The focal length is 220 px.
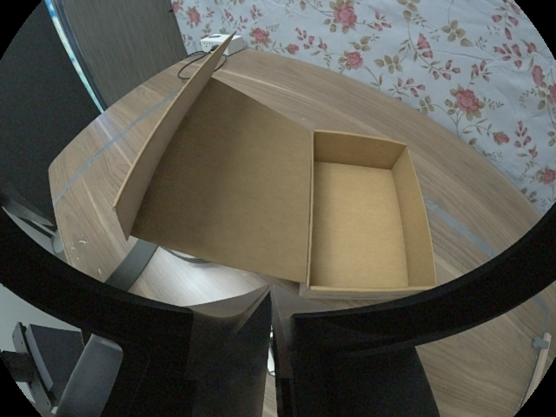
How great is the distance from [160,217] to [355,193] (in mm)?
252

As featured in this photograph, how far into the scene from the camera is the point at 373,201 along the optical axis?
287 mm

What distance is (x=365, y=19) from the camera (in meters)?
0.322

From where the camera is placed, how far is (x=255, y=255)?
0.162m

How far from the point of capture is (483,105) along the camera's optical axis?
28.3 cm

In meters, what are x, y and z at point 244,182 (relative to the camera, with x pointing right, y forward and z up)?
(-0.028, 0.181, 0.022)

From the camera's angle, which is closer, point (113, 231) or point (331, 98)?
point (113, 231)

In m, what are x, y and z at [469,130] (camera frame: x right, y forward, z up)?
(0.452, 0.347, 0.184)

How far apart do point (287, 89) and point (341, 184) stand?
27.8 centimetres

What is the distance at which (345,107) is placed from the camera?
0.400m

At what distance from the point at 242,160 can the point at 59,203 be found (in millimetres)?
477

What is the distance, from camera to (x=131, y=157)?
13.91 inches

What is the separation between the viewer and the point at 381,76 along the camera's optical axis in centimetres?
41.6

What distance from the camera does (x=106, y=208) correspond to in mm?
299

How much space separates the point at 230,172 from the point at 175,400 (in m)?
0.170

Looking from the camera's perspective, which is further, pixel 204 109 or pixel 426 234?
pixel 426 234

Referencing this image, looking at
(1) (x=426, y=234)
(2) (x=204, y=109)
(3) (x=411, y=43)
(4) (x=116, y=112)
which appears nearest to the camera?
(2) (x=204, y=109)
